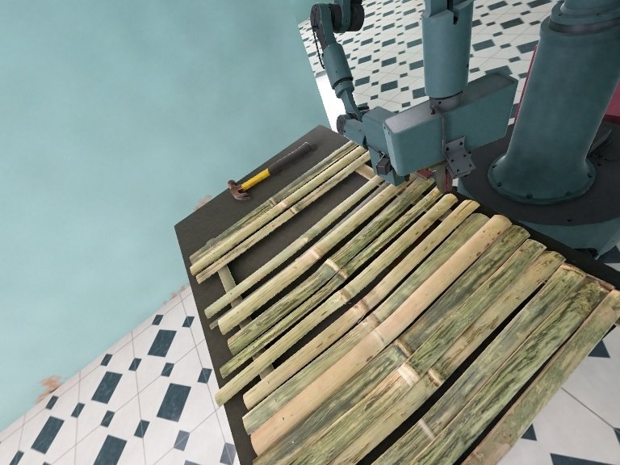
From the camera, how far is the bamboo slat at [417, 228]?
Options: 53.1 centimeters | 112.7 centimeters | 509.2 centimeters | 239.6 centimeters
53.1 centimeters
Which has more distance from the camera: the split bamboo at [545, 329] or the spot at [158, 132]?
Options: the spot at [158, 132] | the split bamboo at [545, 329]
the spot at [158, 132]
Is the spot at [236, 163] less than 70 centimeters away from where the picture was taken?
Options: No | Yes
No
What's the z-distance of the spot at [450, 127] from the camera?
Options: 33.8 centimeters | 17.7 centimeters
33.8 centimeters
I need to know which is nearer the camera, the spot at [262, 121] or the spot at [199, 454].
Options: the spot at [199, 454] | the spot at [262, 121]
the spot at [199, 454]
farther from camera: the spot at [182, 338] than the spot at [479, 174]?
Options: No | Yes
Yes
